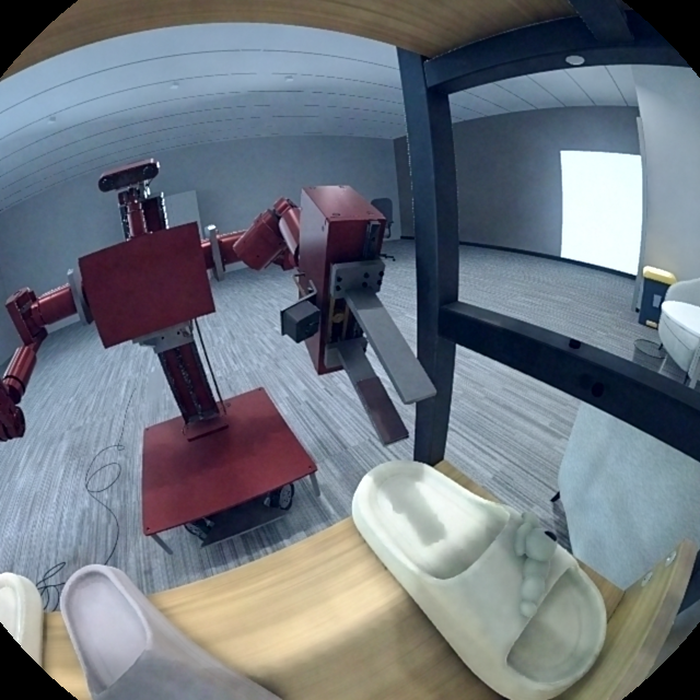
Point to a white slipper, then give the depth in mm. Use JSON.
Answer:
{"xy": [527, 637], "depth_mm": 106}

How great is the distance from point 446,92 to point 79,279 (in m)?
0.80

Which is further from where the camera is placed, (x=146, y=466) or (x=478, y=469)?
(x=478, y=469)

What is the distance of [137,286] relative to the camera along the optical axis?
56.6 centimetres

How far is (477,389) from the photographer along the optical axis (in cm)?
152.5

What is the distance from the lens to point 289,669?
0.12m

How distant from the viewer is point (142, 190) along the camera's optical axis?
0.54 meters

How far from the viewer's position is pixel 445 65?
0.419ft

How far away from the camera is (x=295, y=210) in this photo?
32.9 cm

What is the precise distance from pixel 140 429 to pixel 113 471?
35.5 centimetres

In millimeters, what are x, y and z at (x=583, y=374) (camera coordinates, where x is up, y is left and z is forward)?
(-13, -125, 130)

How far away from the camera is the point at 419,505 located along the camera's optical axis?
222 mm

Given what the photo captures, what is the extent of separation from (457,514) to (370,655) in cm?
12.8

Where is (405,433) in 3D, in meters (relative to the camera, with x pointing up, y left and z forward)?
(-0.059, -0.039, 0.207)

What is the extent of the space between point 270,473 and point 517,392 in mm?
1297

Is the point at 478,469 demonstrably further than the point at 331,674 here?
Yes

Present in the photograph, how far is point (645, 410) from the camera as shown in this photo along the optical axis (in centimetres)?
9.9

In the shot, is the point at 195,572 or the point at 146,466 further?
the point at 146,466
